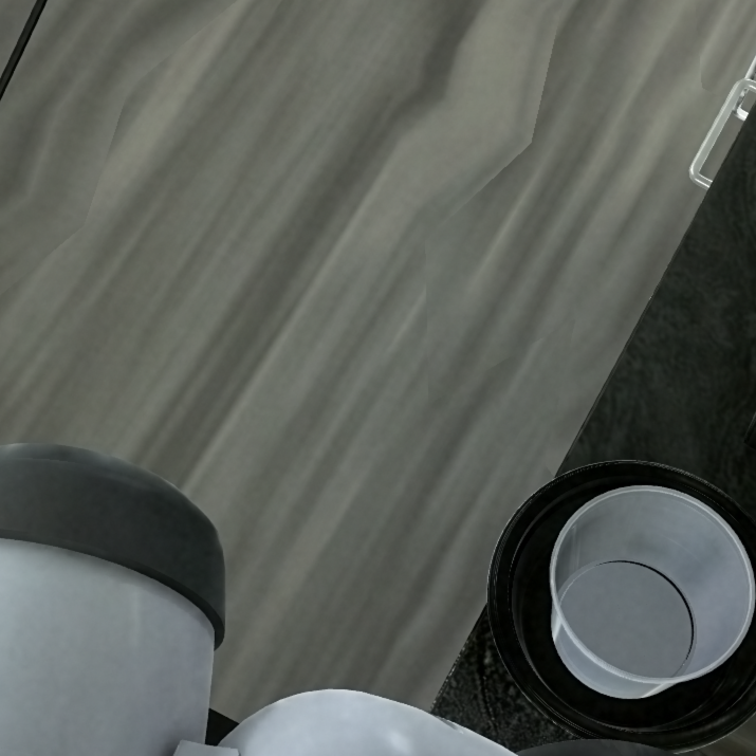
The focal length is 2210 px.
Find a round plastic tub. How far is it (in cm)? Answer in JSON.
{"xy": [605, 604], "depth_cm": 130.8}
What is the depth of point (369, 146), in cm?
242.7
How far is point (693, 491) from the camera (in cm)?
130.4
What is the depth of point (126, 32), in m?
2.441
